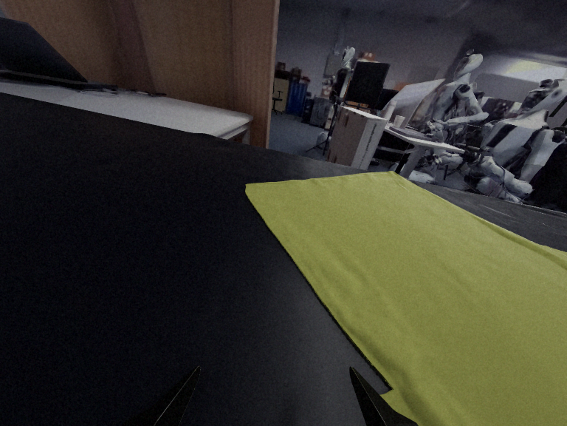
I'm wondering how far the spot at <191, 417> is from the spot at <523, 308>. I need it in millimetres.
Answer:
Close to 353 mm.
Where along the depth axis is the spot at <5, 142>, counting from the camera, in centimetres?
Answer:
About 32.3 cm from the camera.
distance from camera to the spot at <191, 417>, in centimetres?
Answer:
Estimated at 10.5 cm.
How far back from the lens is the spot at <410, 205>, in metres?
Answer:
It's roughly 0.380 m from the lens.
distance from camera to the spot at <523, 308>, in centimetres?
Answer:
Roughly 20.8 cm.
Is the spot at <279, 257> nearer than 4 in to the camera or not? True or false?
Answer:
false
